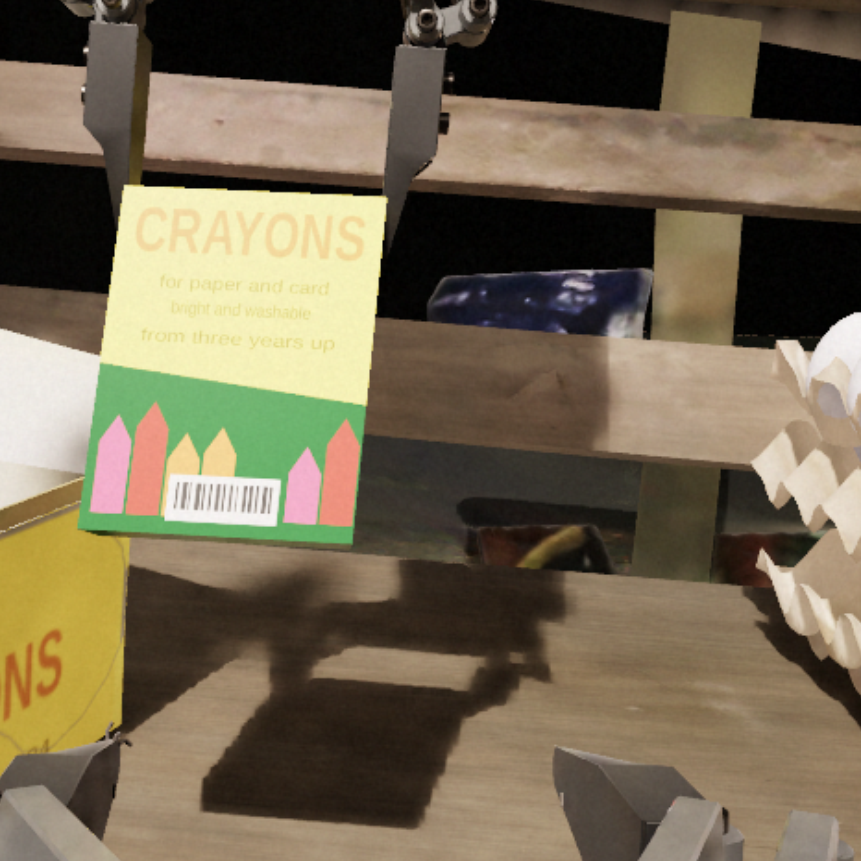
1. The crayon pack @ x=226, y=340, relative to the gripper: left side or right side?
Left.
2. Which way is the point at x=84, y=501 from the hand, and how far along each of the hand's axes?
5.9 cm to the left / 4.4 cm up / 6.5 cm forward.
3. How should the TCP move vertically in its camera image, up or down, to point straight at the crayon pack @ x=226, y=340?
Up.
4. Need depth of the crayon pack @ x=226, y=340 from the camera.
29.6 cm.
